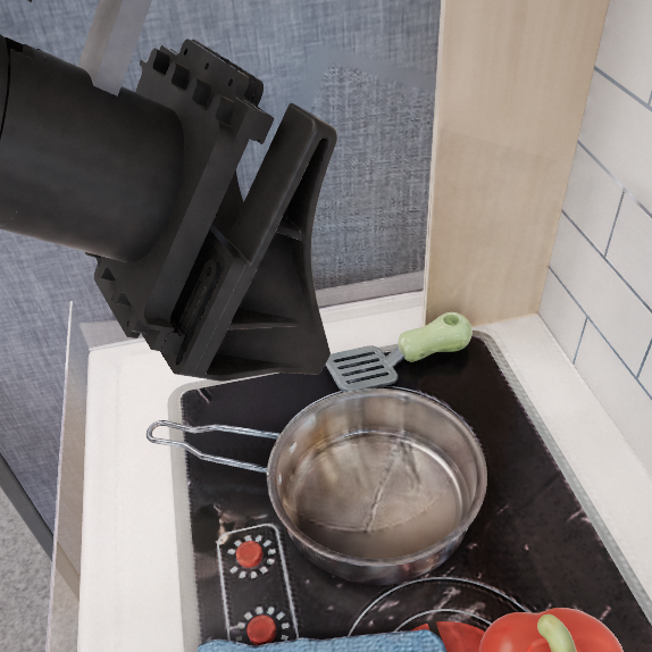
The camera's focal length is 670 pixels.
From the camera's viewpoint, is the silver saucepan seen at (347, 457) closer in than the point at (39, 328)? (yes/no) -> yes
Tell me the distance from the viewpoint to the point at (423, 116). A rough figure will do. Reply in plain English. -> Looking through the camera, the point at (423, 116) is about 46 centimeters away.
I want to know how far the point at (310, 554) is from the camera. A rough figure will do. Reply in plain English. -> The estimated depth of the point at (310, 554) from the camera is 28 centimeters.
Tell me how far into the scene the point at (16, 320) sits, measured from the camera. A rough figure will do. Reply in plain English. -> In this image, the depth of the point at (16, 320) is roughly 49 centimeters.
depth from camera for the point at (218, 239)
A rough figure will do. Reply in plain English. -> The distance between the lens and the point at (218, 239) is 23 centimeters.
Let me know the depth of the point at (573, 191). A rough figure will do. Reply in plain English. -> The distance between the camera and the point at (573, 191) comes out to 36 centimeters.
